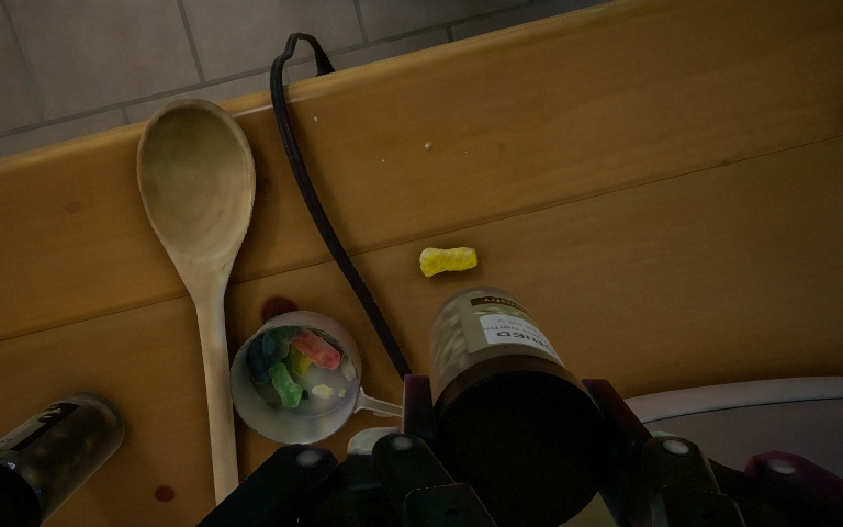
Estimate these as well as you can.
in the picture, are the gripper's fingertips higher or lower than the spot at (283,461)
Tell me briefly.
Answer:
In the picture, the gripper's fingertips appear higher than the spot at (283,461).
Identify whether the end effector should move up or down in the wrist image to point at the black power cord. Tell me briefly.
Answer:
Up, in its own frame.
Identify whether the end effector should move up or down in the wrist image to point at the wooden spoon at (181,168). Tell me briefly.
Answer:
Up, in its own frame.
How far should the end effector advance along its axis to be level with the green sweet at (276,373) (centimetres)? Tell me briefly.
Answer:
Around 13.1cm to go.
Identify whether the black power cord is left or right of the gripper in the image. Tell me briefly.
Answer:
Looks like left.
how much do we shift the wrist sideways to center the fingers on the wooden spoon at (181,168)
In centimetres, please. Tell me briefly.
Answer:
For the wooden spoon at (181,168): 13.2cm to the left.
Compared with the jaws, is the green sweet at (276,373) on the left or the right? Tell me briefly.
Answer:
Left, no doubt.
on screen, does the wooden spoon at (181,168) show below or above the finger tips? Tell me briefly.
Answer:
The wooden spoon at (181,168) appears above the finger tips in the picture.
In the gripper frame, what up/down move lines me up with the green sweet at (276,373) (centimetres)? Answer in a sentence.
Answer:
In the tool frame, the vertical correction needed to align with the green sweet at (276,373) is 4.5cm down.
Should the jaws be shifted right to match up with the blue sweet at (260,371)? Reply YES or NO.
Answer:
NO
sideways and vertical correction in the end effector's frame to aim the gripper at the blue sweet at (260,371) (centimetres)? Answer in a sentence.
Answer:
Aligning the claw with the blue sweet at (260,371) in the gripper's frame takes 10.0cm to the left and 4.4cm down.
